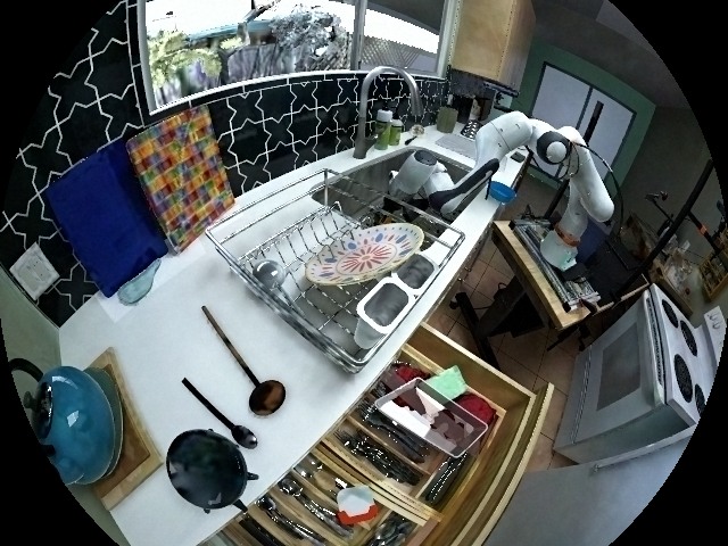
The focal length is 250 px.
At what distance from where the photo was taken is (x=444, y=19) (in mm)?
930

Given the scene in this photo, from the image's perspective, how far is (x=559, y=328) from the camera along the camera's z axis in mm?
732

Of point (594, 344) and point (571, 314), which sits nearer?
point (571, 314)

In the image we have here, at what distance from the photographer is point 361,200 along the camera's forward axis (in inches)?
22.44

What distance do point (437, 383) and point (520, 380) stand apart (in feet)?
3.955

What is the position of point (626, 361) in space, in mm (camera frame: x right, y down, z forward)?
(1366, 459, 743)

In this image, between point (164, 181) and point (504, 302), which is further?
point (504, 302)

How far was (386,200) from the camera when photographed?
2.754 feet

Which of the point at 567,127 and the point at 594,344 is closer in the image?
the point at 567,127

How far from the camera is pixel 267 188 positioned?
741 mm

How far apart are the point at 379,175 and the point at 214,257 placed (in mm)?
753

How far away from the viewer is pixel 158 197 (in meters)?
0.421

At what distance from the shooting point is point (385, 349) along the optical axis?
423mm

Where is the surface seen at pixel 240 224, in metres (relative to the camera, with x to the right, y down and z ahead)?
(-0.330, -0.129, 0.613)

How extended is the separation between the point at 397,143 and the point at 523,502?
1.823 metres

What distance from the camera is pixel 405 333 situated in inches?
17.57

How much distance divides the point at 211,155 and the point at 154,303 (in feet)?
1.291
